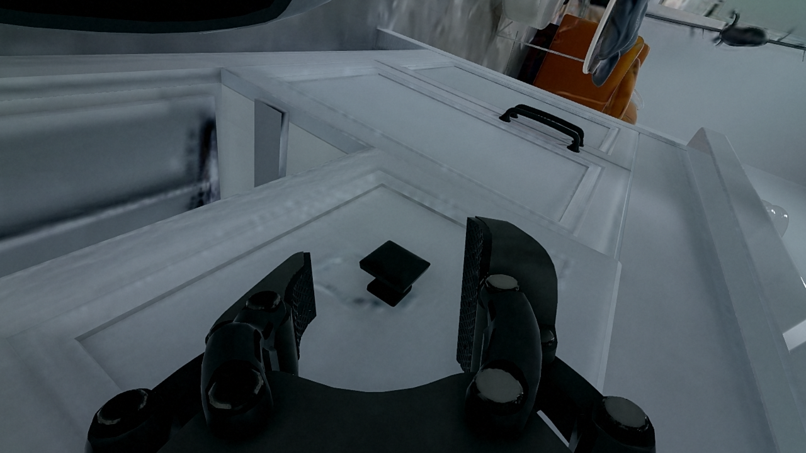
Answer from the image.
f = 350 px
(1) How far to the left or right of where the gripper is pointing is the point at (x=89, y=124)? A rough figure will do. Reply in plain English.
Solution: I need to move sideways to line up with the point at (x=89, y=124), and the move is 28 centimeters to the left.
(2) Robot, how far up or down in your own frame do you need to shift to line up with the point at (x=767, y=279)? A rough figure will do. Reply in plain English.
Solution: In the gripper's frame, the point at (x=767, y=279)'s up/down displacement from the approach line is 8 centimeters down.
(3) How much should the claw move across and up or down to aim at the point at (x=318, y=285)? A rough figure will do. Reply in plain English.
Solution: Aiming the tool tip at the point at (x=318, y=285) without moving forward requires 4 centimeters to the left and 3 centimeters down.
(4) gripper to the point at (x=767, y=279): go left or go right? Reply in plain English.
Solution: Relative to the gripper, the point at (x=767, y=279) is on the right.
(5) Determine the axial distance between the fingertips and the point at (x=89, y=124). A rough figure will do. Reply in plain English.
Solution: Moving straight along its axis, the tool tip reaches the level of the point at (x=89, y=124) after 21 centimeters.
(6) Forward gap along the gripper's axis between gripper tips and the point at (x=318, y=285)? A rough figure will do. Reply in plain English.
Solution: Depth-wise, along the approach, the point at (x=318, y=285) lies in front of the fingers by 3 centimeters.
